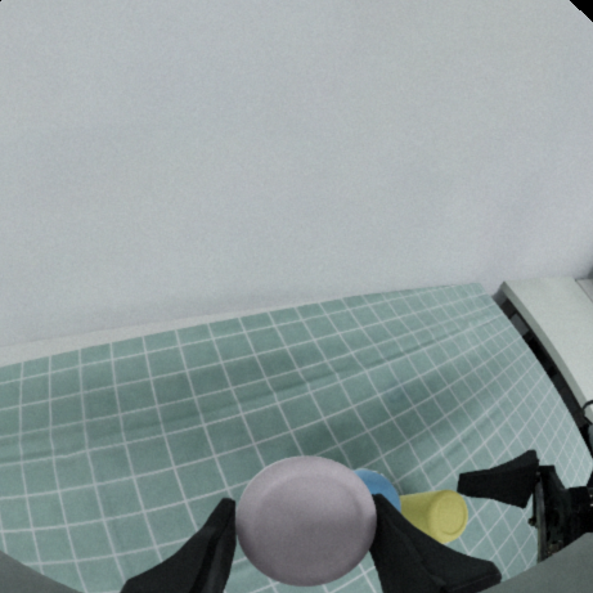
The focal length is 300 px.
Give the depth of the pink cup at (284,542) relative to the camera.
84 mm
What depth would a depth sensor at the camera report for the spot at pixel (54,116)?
158 mm
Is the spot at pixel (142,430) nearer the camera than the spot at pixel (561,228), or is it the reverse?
The spot at pixel (142,430)
